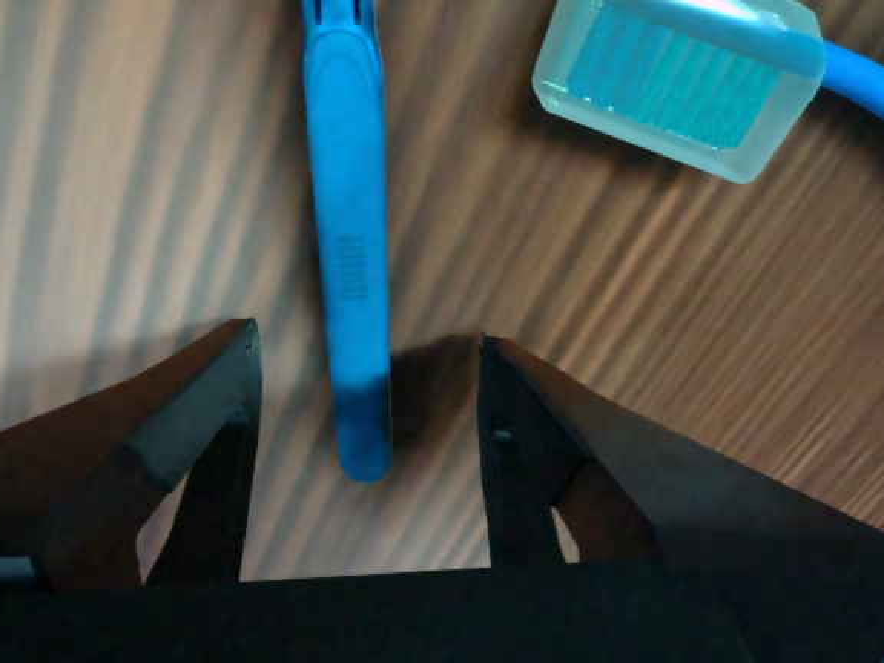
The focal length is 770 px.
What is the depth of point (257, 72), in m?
0.118
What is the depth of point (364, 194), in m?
0.110
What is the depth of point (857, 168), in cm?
12.5
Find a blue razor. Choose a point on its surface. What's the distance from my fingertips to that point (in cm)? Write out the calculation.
Where the fingertips would meet: pixel (372, 370), depth ≈ 13.5 cm
Blue razor: pixel (359, 115), depth ≈ 10.3 cm
Forward = object depth - fingertip depth = 10.3 - 13.5 = -3.2 cm
Right of the fingertips ≈ 0.0 cm
Down from the fingertips ≈ -3.5 cm
Straight-line distance = sqrt(forward^2 + right^2 + down^2) = sqrt((-3.2)^2 + 0.0^2 + (-3.5)^2) = 4.7 cm
